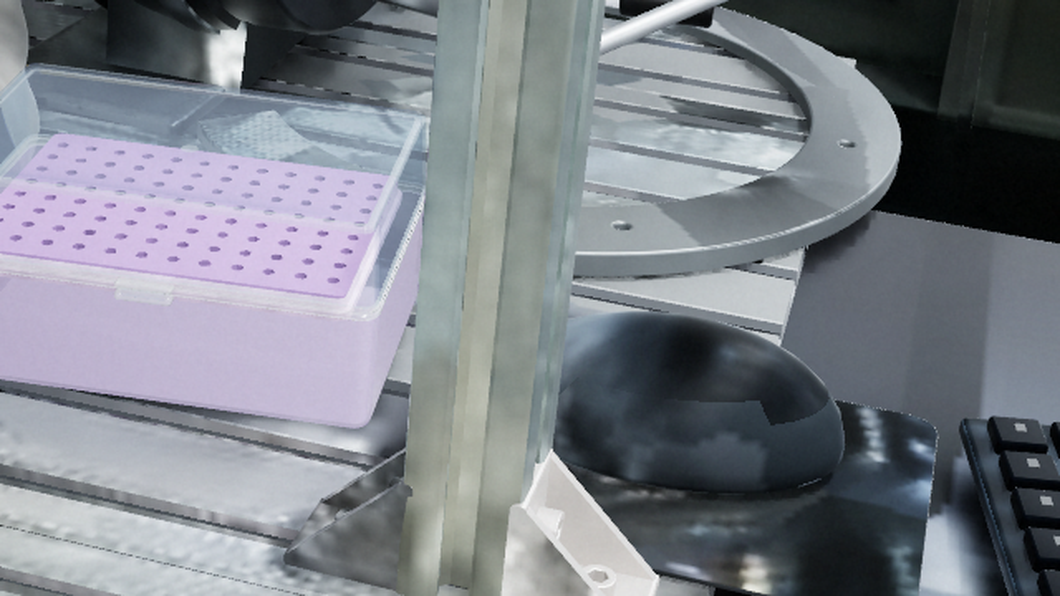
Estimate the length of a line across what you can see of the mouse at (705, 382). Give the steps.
Real span: about 4.9 cm
Edges: (692, 493), (713, 319)
Span in the image = sqrt((713 - 692)^2 + (493 - 319)^2) = 175 px
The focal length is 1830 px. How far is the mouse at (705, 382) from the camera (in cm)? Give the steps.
Distance from the camera = focal length * real span / span in the image = 1830 * 4.9 / 175 = 51.2 cm
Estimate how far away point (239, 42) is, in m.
0.695
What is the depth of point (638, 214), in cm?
63.2
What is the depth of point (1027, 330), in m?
0.633
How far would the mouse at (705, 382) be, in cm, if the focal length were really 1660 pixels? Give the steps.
Distance from the camera = focal length * real span / span in the image = 1660 * 4.9 / 175 = 46.5 cm
